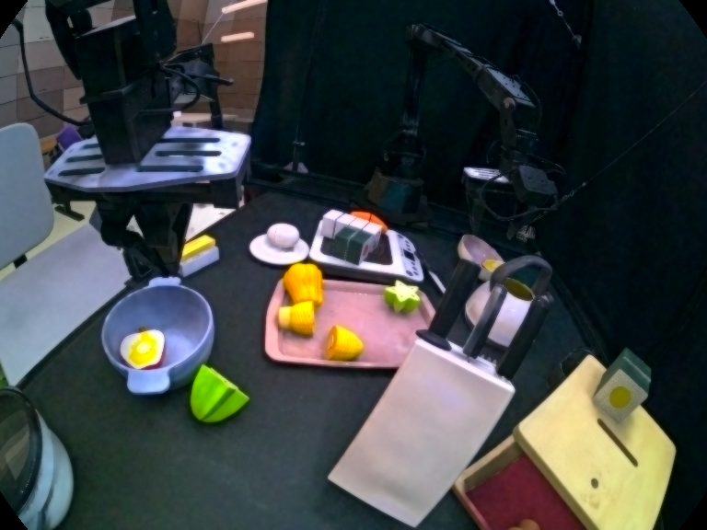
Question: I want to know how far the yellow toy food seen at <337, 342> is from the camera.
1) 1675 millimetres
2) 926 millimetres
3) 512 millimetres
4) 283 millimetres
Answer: 4) 283 millimetres

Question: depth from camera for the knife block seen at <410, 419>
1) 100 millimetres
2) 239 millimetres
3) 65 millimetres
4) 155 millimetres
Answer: 4) 155 millimetres

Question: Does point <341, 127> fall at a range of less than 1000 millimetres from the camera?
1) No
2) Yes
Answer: 2) Yes

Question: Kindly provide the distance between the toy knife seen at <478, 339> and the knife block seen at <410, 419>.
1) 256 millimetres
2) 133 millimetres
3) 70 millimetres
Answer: 3) 70 millimetres

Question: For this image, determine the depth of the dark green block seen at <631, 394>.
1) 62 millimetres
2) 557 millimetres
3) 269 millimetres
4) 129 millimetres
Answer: 4) 129 millimetres

